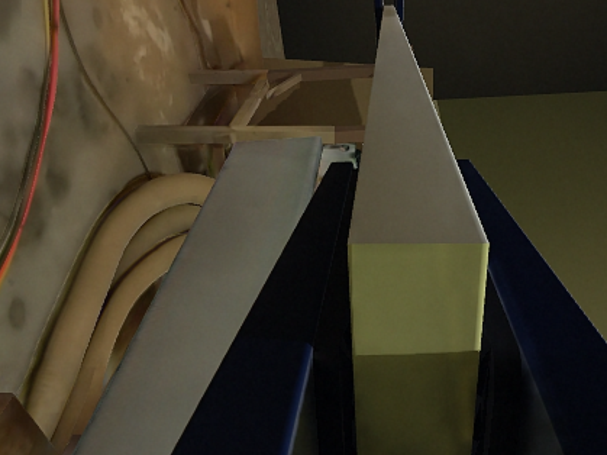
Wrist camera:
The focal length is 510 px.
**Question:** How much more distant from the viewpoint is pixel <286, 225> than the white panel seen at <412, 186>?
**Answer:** Approximately 25.8 centimeters.

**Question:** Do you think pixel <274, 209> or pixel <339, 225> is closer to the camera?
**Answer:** Pixel <339, 225>.

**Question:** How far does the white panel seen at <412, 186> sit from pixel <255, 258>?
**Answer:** Approximately 23.9 centimeters.

